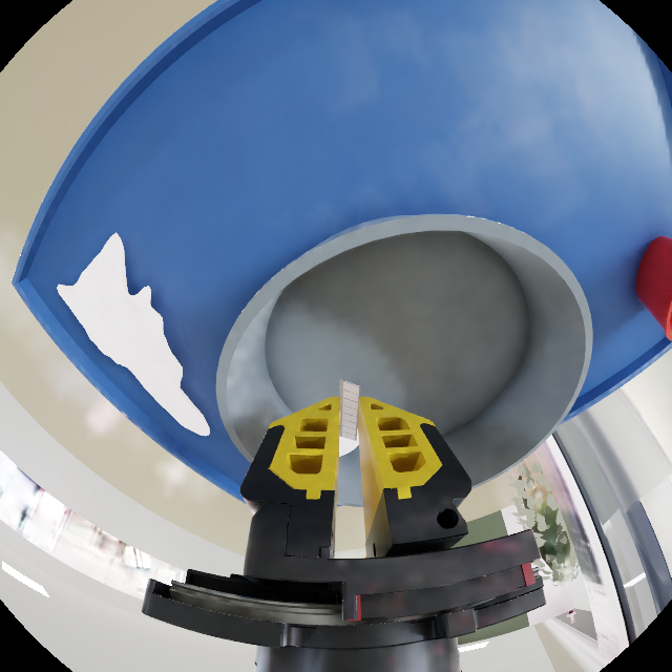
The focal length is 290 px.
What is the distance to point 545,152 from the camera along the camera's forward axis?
0.097 meters

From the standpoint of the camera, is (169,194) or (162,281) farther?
(162,281)

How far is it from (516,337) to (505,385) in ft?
0.129

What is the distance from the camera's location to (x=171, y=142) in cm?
9.9

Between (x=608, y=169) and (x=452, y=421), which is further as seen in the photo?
(x=452, y=421)

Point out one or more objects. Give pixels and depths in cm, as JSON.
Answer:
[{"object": "white cloth", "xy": [112, 314], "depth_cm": 14.0}]

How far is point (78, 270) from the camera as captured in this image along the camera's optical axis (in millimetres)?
132

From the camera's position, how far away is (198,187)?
0.113m

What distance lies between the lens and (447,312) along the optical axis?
0.142 meters

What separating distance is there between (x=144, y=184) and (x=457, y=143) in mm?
147

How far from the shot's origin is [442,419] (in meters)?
0.188

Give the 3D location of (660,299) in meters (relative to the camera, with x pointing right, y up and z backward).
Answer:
(0.207, 0.023, -0.103)

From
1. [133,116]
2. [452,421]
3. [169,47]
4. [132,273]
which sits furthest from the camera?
[452,421]

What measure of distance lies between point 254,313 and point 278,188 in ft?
0.201

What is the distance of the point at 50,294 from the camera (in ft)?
0.459

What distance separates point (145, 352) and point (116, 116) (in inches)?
5.25

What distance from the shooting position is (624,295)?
0.445ft

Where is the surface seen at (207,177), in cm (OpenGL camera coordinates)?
(-5.8, 7.1, -11.1)
